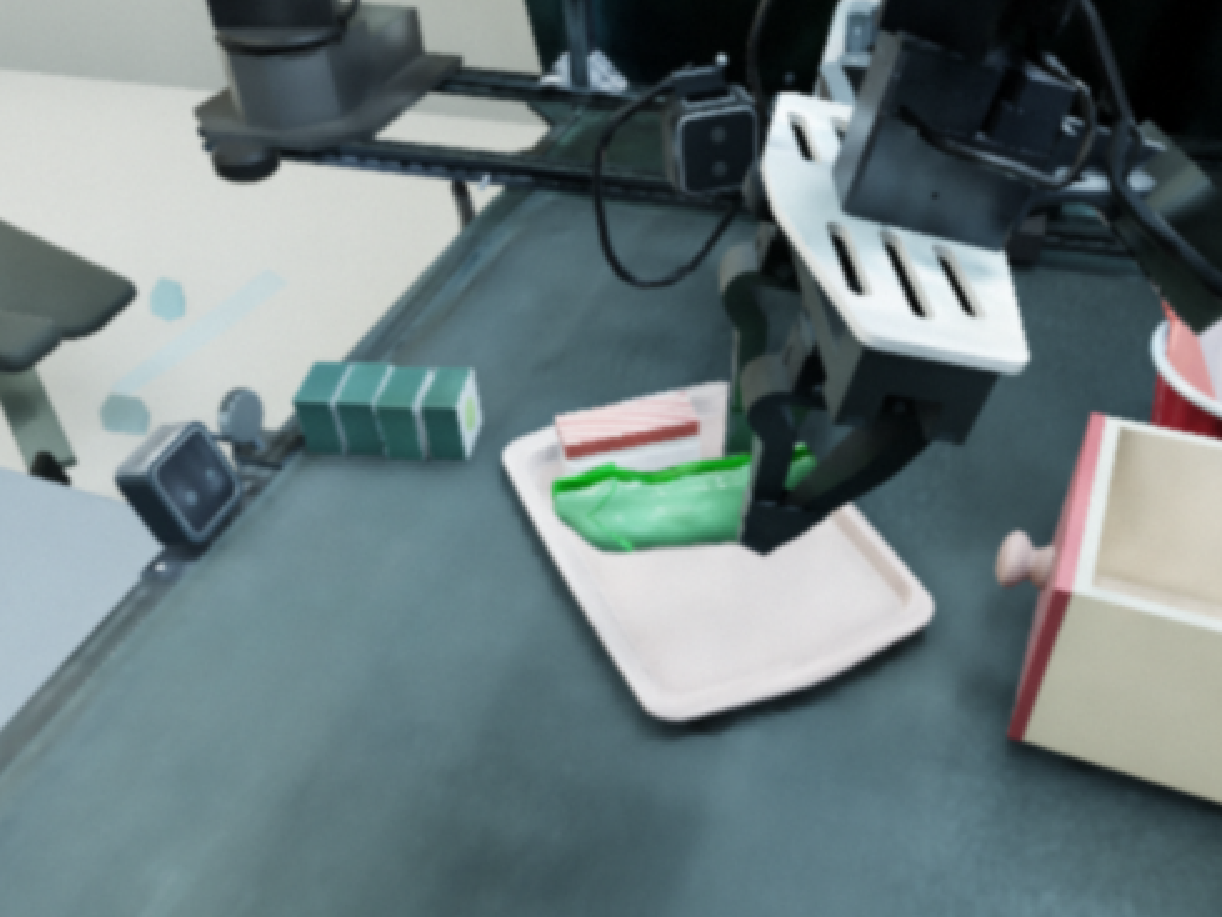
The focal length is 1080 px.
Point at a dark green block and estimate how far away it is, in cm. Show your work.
Location: (323, 396)
Opposite edges: (318, 452), (323, 362)
Size in the image = sqrt((323 - 318)^2 + (452 - 362)^2) = 90 px
Physical size ≈ 5.0 cm
Depth = focal length * physical size / size in the image = 1080 * 5.0 / 90 = 60.0 cm
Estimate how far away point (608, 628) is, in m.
0.49
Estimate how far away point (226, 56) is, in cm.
85.0
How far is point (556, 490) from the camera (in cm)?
36.6
